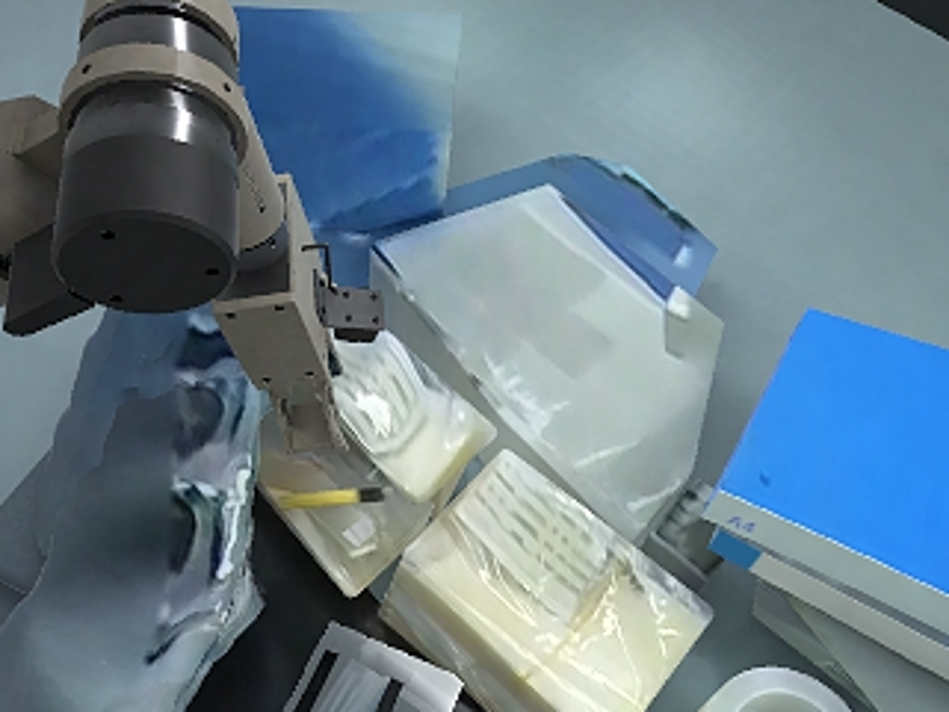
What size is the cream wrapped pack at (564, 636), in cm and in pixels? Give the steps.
True span ≈ 18.7 cm
Endpoints: (425, 527), (648, 702)
Span in the image = sqrt((648 - 425)^2 + (702 - 527)^2) = 283 px
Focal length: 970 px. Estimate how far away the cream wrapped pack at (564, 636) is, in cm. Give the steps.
Depth = focal length * true span / span in the image = 970 * 18.7 / 283 = 64.1 cm
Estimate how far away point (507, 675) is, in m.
0.64
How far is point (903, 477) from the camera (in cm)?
63.5
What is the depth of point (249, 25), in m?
0.91
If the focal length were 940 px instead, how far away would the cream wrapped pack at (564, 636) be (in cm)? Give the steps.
Depth = focal length * true span / span in the image = 940 * 18.7 / 283 = 62.1 cm
